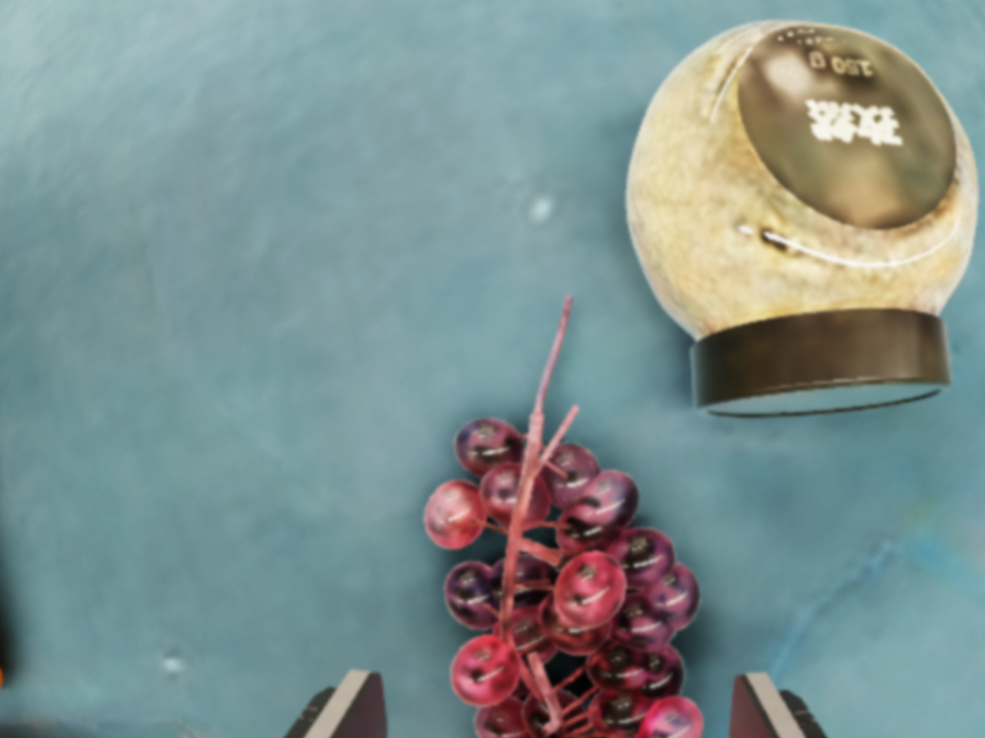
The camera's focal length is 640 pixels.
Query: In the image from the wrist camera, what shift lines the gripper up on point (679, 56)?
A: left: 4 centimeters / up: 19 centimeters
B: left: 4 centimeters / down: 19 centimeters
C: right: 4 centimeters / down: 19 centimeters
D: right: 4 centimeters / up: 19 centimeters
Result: D
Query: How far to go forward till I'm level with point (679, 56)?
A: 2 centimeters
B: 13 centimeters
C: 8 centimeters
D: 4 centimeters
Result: C
